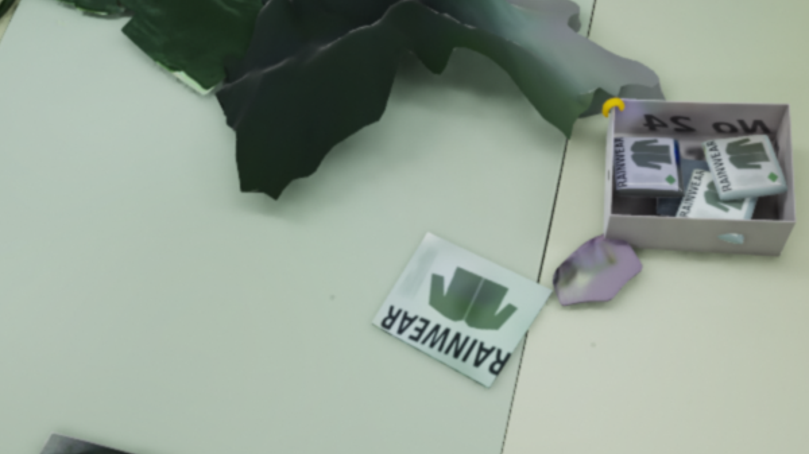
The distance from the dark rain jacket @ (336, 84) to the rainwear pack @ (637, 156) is 0.6 m.
